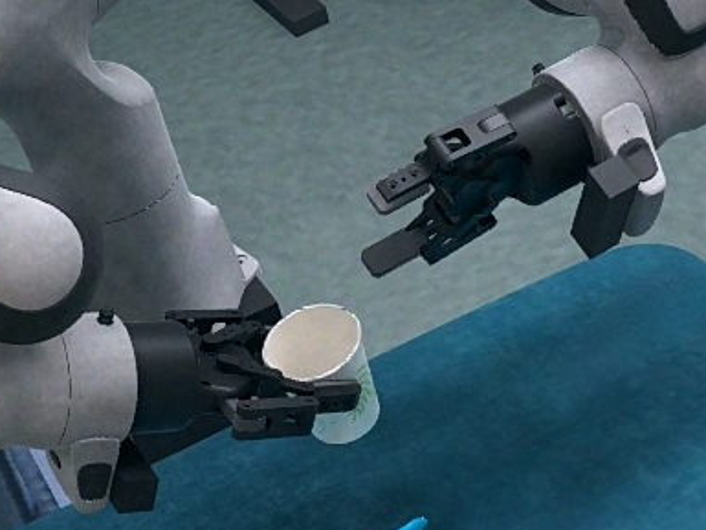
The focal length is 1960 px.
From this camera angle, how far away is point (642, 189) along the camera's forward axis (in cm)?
131.4

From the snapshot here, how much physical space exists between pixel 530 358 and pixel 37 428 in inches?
17.99

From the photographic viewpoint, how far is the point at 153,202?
1.556 metres

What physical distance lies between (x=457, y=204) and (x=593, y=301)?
0.944 feet

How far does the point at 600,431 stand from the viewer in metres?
1.468

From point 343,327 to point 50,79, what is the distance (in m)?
0.281

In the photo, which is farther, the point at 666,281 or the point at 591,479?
the point at 666,281

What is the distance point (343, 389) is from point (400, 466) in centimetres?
16.3

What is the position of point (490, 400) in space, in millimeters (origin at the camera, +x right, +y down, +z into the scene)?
(107, 106, 1523)

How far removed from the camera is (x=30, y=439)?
1.254 metres

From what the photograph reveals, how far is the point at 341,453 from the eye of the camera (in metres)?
1.513

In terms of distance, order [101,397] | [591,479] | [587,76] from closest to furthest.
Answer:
[101,397] < [587,76] < [591,479]

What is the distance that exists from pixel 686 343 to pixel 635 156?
0.250 metres

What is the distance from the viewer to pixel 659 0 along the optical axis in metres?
1.315

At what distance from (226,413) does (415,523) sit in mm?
162

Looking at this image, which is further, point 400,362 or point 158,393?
point 400,362

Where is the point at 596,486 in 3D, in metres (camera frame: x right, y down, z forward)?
(0.178, 0.162, 1.423)

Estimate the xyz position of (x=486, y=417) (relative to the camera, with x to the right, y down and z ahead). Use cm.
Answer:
(10.3, 11.7, 150.9)

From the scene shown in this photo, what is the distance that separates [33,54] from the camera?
1413mm

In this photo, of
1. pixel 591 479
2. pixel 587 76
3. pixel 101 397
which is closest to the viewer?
pixel 101 397

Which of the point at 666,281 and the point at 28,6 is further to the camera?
the point at 666,281

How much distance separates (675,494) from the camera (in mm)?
1400

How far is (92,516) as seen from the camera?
1.520 metres
